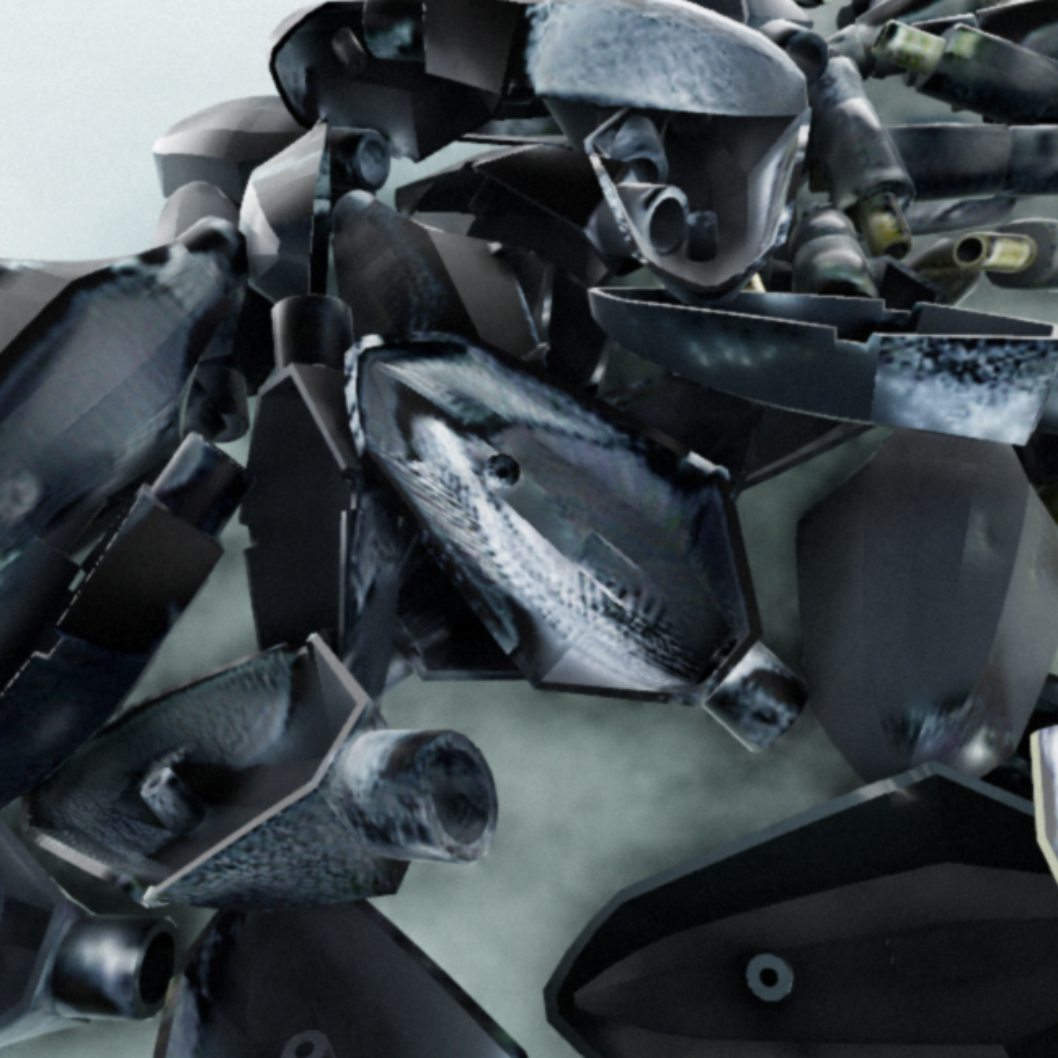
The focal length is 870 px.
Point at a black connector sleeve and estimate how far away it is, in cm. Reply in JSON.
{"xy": [1032, 255], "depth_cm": 18.8}
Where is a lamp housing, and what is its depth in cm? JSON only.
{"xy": [204, 820], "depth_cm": 15.2}
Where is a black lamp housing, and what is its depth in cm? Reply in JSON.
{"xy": [296, 183], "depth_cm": 16.6}
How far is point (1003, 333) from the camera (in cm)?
14.9
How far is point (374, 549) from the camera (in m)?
0.152
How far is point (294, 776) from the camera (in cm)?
14.8
